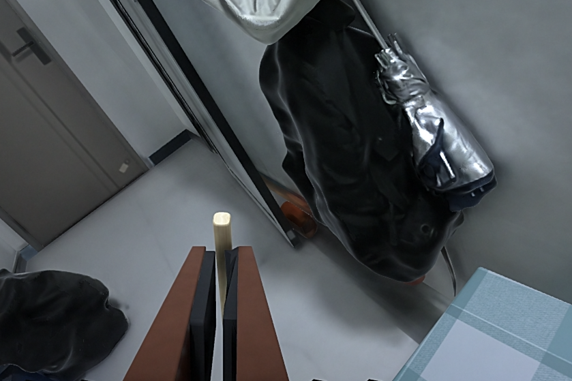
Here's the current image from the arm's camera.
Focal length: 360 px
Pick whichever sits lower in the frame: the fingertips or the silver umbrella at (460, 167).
the fingertips
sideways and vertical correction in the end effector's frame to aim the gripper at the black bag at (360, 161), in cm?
16.5 centimetres right, 2.4 centimetres down
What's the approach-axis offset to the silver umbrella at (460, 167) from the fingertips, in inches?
13.4 inches
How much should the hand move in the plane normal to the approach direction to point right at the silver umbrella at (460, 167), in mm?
283 millimetres right, 28 millimetres down
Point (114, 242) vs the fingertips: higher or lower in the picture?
higher
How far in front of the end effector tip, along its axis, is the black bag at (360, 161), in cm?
36.5 centimetres
